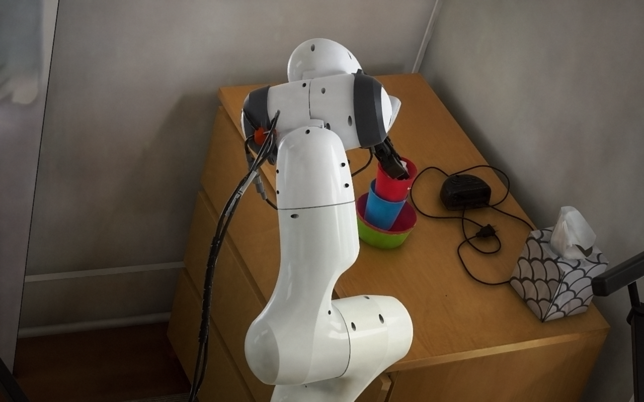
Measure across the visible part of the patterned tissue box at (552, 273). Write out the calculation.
Real size: about 17.9 cm
Edge pixels: (521, 298), (594, 243)
Size in the image = sqrt((594 - 521)^2 + (298 - 243)^2) = 91 px
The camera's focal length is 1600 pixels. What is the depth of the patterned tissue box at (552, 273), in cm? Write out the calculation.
Distance from the camera = focal length * real size / size in the image = 1600 * 17.9 / 91 = 314.7 cm
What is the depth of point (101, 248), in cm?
362.4
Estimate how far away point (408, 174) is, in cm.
296.9
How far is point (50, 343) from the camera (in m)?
3.680
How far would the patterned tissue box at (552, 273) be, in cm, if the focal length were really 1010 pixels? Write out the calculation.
Distance from the camera = focal length * real size / size in the image = 1010 * 17.9 / 91 = 198.7 cm
